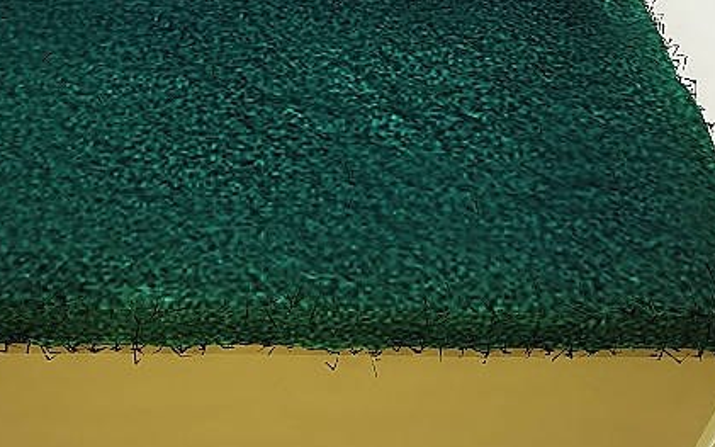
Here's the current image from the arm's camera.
Input: How far is pixel column 556, row 62 away from pixel column 138, row 206?
[A] 54 millimetres
[B] 35 millimetres
[C] 23 millimetres
[D] 83 millimetres
Output: B
Input: How far is pixel column 393, row 77 away from pixel column 175, row 337?
[A] 27 millimetres
[B] 54 millimetres
Output: A
Input: How far is pixel column 571, row 269 away from pixel column 87, row 56?
[A] 58 millimetres
[B] 39 millimetres
[C] 18 millimetres
[D] 27 millimetres
Output: B
Input: Estimate the camera's range to pixel column 138, row 206.
[A] 74 millimetres
[B] 48 millimetres
[C] 31 millimetres
Output: A
